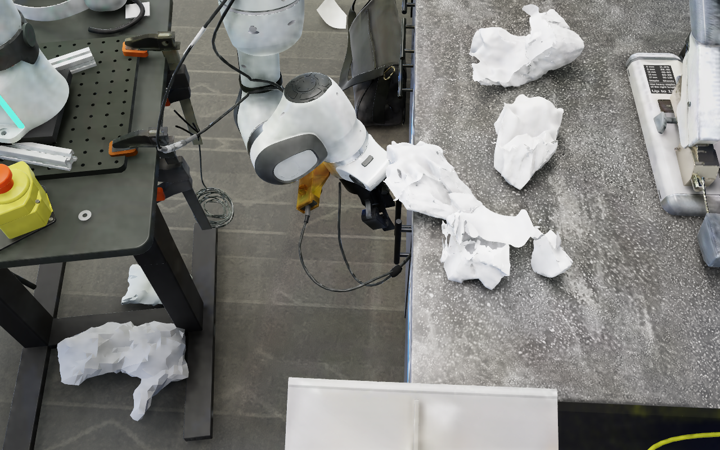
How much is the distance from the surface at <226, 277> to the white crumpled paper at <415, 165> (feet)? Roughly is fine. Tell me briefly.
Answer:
About 4 feet.
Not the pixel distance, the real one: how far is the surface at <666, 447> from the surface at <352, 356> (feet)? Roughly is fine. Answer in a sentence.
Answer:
That's roughly 3 feet.
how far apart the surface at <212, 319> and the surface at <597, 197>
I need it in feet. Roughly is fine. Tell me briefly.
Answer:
Best guess: 4 feet.
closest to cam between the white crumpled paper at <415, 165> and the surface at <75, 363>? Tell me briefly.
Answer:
Closer: the white crumpled paper at <415, 165>
